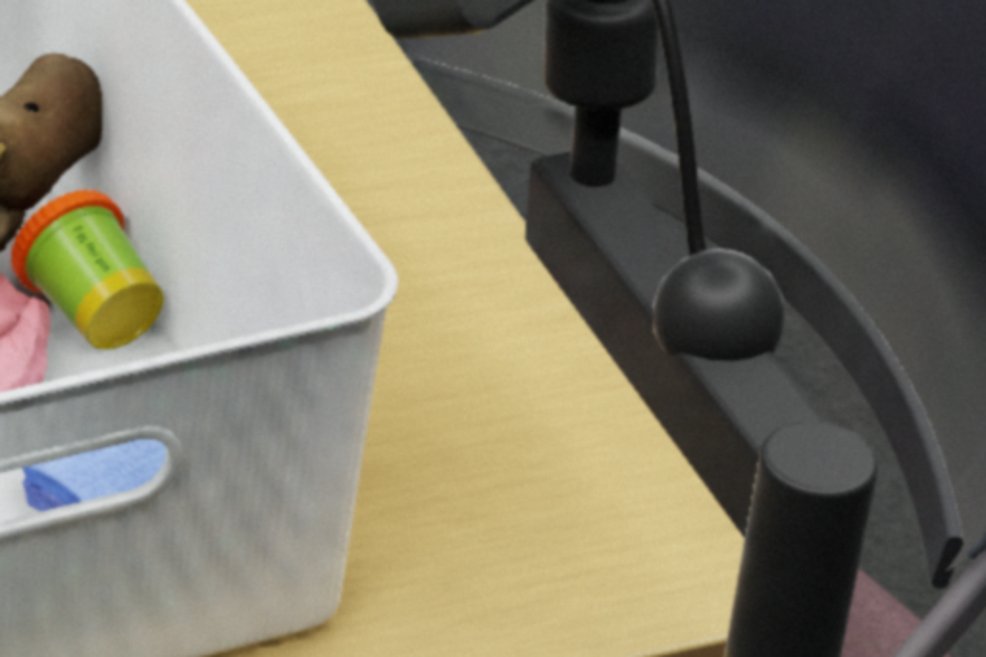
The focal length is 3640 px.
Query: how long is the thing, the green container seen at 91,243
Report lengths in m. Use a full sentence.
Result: The actual length of the green container seen at 91,243 is close to 0.07 m.
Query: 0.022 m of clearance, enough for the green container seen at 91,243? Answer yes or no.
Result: no
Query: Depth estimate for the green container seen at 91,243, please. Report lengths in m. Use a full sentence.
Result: The distance between the lens and the green container seen at 91,243 is 1.52 m.
